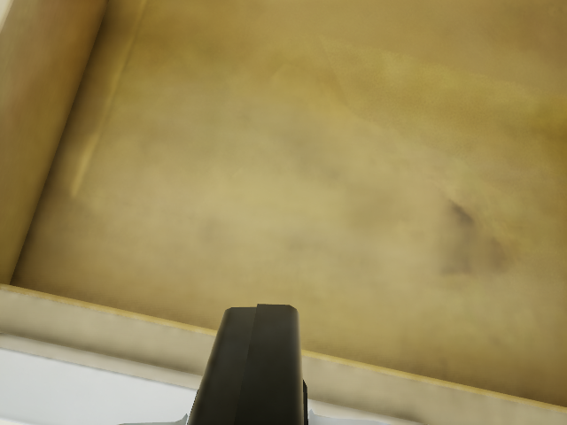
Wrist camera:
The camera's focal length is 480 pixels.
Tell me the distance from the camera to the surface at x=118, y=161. Approximately 27.3 centimeters.
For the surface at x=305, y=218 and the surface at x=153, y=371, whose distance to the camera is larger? The farther one is the surface at x=305, y=218.
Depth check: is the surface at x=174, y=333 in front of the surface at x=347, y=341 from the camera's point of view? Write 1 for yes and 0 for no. 1
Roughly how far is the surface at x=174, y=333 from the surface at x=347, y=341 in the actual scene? Around 11.8 centimeters, point to point.
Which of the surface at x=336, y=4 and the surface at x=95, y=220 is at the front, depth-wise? The surface at x=95, y=220 sits closer.
